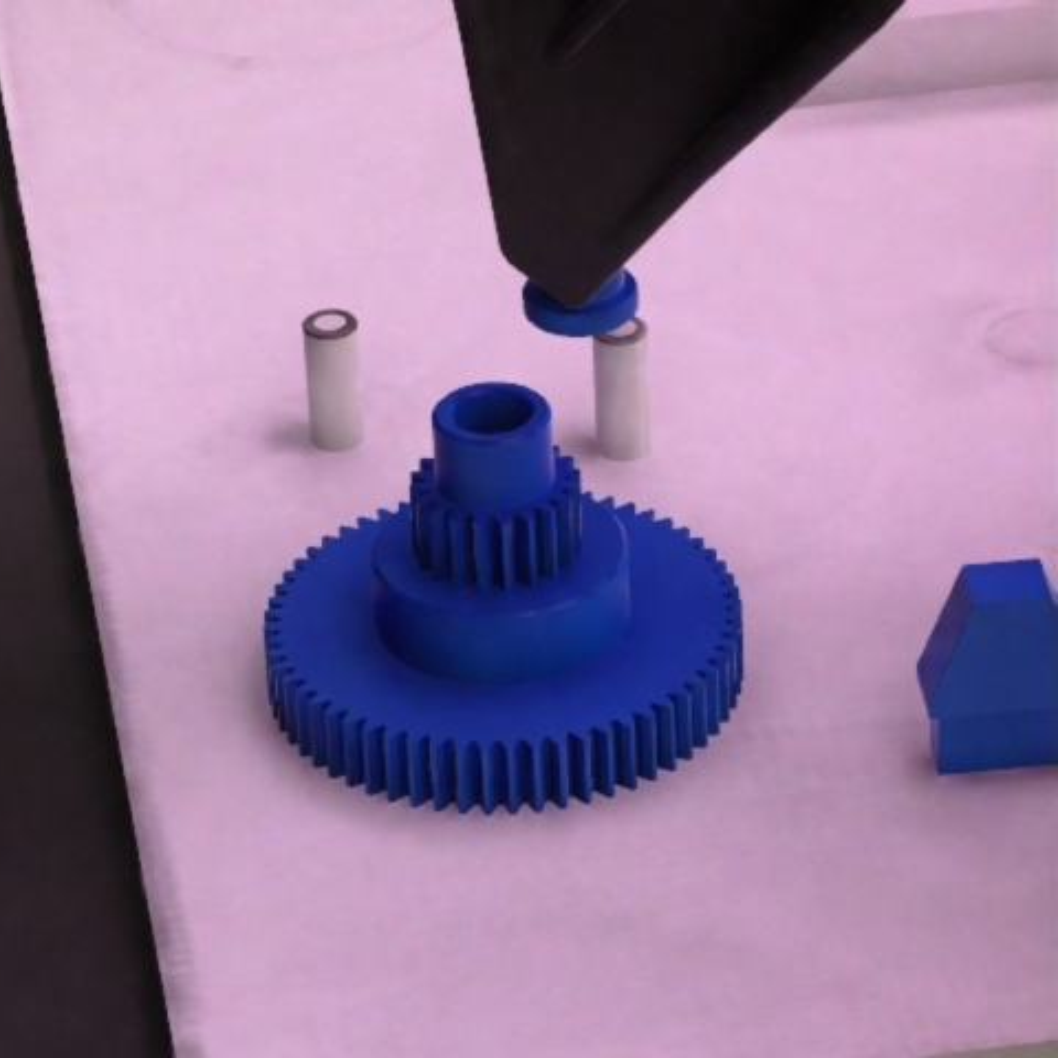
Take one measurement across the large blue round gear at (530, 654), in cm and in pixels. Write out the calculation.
Real span ≈ 6.1 cm
Endpoints: (266, 667), (742, 644)
Span in pixels = √((742 - 266)² + (667 - 644)²) = 477 px
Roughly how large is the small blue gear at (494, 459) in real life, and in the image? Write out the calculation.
Real span ≈ 2.6 cm
Endpoints: (491, 381), (499, 585)
Span in pixels = √((499 - 491)² + (585 - 381)²) = 204 px
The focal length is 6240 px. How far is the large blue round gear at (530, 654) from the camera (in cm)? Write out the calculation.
Depth = focal length × real span / span in pixels = 6240 × 6.1 / 477 = 79.8 cm
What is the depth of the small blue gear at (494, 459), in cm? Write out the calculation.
Depth = focal length × real span / span in pixels = 6240 × 2.6 / 204 = 79.5 cm
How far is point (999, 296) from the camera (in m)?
0.890
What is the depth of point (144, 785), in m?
0.802
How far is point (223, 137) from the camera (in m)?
0.944
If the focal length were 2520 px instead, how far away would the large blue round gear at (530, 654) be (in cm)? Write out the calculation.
Depth = focal length × real span / span in pixels = 2520 × 6.1 / 477 = 32.2 cm
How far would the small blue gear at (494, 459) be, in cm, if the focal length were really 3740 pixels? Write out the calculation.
Depth = focal length × real span / span in pixels = 3740 × 2.6 / 204 = 47.7 cm
